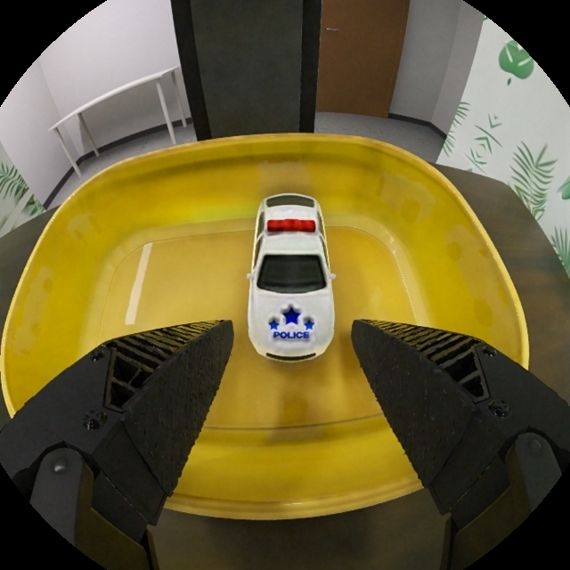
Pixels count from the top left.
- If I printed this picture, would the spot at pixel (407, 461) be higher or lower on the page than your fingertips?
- The spot at pixel (407, 461) is lower in the picture.
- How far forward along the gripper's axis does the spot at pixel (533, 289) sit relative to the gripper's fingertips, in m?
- About 0.040 m.
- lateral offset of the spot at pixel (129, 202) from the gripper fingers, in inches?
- For the spot at pixel (129, 202): 4.5 in left.
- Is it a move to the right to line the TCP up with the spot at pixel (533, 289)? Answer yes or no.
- yes
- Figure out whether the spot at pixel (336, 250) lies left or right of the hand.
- right
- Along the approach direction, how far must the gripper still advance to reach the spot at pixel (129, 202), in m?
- It's 0.050 m.
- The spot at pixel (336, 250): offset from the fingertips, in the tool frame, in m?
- Shift 0.031 m right, 0.030 m up and 0.059 m forward.
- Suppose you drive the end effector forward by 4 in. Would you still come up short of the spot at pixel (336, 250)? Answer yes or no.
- no
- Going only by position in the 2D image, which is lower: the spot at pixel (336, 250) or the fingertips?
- In the 2D image, the fingertips appear lower than the spot at pixel (336, 250).
